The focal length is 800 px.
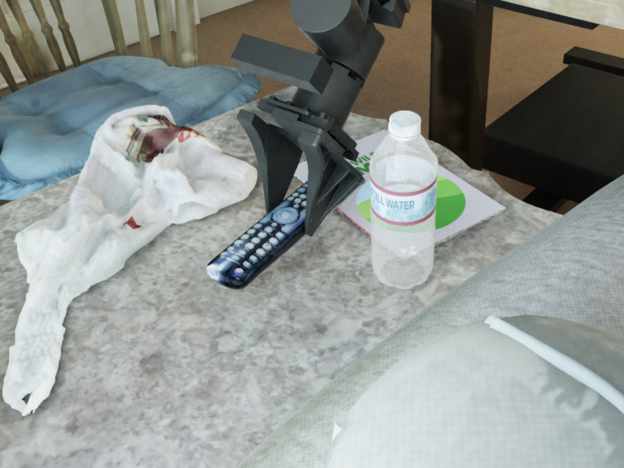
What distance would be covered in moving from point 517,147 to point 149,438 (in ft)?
4.034

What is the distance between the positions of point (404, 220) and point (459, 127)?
55.9cm

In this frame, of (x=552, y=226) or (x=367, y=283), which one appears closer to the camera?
(x=552, y=226)

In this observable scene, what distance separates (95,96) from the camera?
1417 millimetres

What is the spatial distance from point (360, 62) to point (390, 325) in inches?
10.06

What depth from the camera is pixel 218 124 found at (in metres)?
1.110

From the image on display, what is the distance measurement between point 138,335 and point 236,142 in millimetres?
364

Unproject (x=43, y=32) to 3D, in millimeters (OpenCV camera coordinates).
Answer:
(-509, -383, 1541)

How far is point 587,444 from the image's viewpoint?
0.989ft

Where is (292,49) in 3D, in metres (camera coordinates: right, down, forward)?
(-0.017, -0.161, 0.698)

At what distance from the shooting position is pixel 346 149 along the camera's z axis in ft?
2.622

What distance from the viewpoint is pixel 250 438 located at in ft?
2.230

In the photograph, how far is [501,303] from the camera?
584 millimetres

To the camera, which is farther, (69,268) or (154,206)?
(154,206)

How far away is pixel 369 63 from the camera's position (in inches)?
30.58

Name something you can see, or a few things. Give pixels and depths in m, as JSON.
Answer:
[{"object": "clear plastic water bottle", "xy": [400, 227], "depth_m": 0.753}, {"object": "white tea towel", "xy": [156, 161], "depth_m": 0.936}, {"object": "black remote control", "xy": [229, 266], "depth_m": 0.755}]

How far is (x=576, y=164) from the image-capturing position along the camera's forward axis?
1632 millimetres

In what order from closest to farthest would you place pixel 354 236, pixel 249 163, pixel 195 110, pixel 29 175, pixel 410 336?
pixel 410 336 < pixel 354 236 < pixel 249 163 < pixel 29 175 < pixel 195 110
